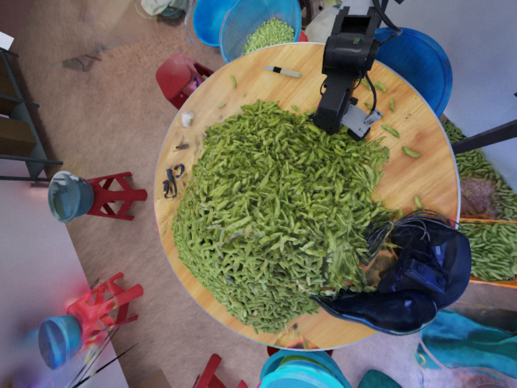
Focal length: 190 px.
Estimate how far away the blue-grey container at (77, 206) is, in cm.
155.5
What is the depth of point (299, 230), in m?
0.479
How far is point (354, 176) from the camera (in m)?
0.598
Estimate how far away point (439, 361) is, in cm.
110.8
